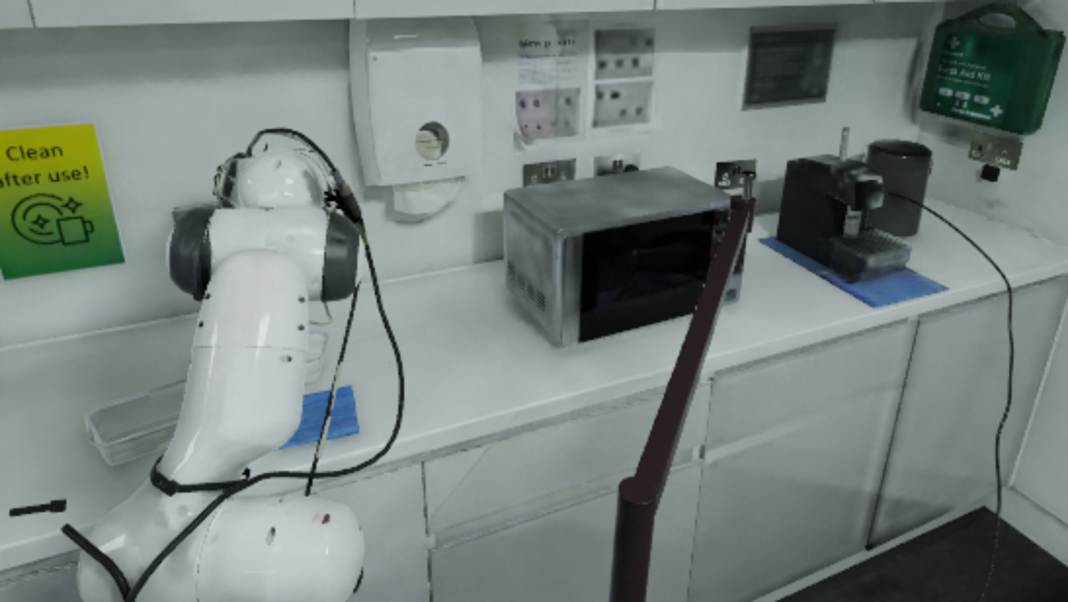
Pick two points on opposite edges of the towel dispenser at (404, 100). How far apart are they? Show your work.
Real size ≈ 27.6 cm
Edge pixels: (351, 102), (483, 99)
Size in the image = √((483 - 351)² + (102 - 99)²) = 132 px
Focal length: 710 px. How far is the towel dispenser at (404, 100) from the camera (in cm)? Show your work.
Depth = focal length · real size / size in the image = 710 · 27.6 / 132 = 148.5 cm
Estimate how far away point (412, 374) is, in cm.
134.0
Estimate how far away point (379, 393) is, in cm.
128.1
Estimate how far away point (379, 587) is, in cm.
125.3
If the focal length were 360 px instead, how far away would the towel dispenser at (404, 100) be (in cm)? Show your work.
Depth = focal length · real size / size in the image = 360 · 27.6 / 132 = 75.3 cm
